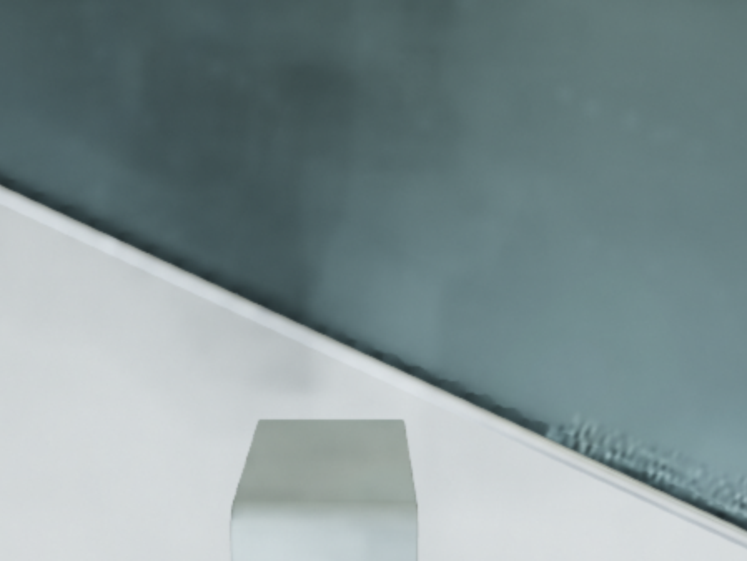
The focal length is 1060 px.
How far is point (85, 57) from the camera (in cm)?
19.7
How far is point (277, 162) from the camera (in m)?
0.20
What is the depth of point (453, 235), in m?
0.20
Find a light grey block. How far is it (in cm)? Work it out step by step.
Location: (340, 555)
Edge pixels: (231, 559), (417, 559)
Apparent size = 417 - 231 = 186 px
Actual size ≈ 2.1 cm
Depth = focal length * actual size / apparent size = 1060 * 2.1 / 186 = 12.0 cm
